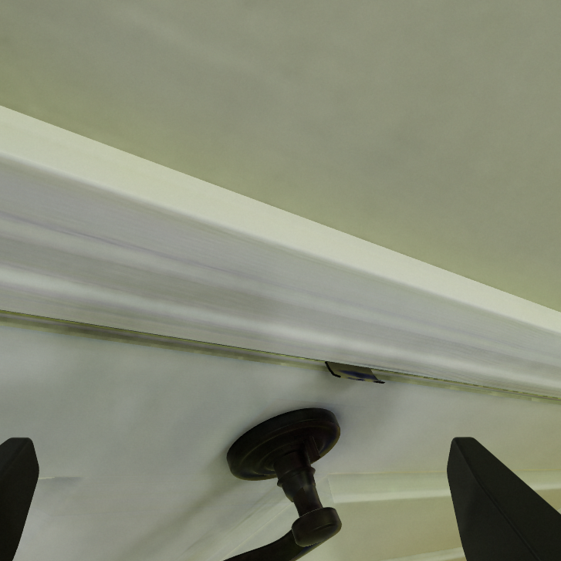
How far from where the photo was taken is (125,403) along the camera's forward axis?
0.243 metres

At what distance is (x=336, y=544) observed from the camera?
0.534 meters

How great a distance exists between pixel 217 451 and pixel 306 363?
0.076m

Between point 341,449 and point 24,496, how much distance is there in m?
0.272

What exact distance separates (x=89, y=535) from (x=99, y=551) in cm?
3.0

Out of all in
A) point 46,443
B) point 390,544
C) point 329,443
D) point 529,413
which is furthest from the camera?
point 390,544

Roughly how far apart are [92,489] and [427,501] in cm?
34.3

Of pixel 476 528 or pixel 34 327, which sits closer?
pixel 476 528

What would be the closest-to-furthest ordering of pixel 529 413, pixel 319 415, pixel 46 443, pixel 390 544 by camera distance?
1. pixel 46 443
2. pixel 319 415
3. pixel 529 413
4. pixel 390 544

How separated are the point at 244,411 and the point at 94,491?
0.089m

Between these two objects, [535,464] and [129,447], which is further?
[535,464]

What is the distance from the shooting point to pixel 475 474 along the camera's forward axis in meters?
0.105

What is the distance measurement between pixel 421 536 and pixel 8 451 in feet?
2.011

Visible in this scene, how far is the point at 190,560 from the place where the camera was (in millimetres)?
427

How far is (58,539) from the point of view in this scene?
32.1 centimetres

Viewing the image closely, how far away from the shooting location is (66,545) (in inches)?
13.08

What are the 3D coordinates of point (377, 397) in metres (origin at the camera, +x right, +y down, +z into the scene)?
(0.054, 0.066, 0.323)

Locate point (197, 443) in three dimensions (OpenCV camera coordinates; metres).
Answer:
(-0.042, 0.083, 0.291)

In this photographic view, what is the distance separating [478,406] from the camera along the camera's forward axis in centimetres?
38.6

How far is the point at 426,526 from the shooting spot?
60.3 cm

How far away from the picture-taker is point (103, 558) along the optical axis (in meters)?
0.366

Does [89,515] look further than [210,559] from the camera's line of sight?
No

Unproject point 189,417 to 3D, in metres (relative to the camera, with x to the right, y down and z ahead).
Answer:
(-0.043, 0.064, 0.269)
